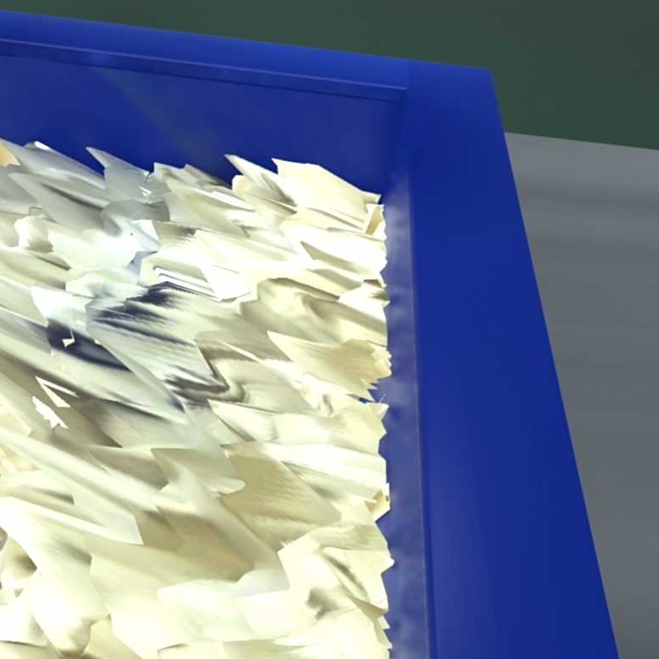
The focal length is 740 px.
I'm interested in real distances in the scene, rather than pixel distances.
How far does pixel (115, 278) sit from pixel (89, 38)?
7.3 centimeters
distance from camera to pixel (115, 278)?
19.3 centimeters
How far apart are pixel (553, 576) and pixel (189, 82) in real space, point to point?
16.3 centimeters
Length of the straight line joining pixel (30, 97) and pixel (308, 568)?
16.0 centimeters
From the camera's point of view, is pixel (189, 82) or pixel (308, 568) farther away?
pixel (189, 82)
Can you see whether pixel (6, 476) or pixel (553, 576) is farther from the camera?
pixel (6, 476)
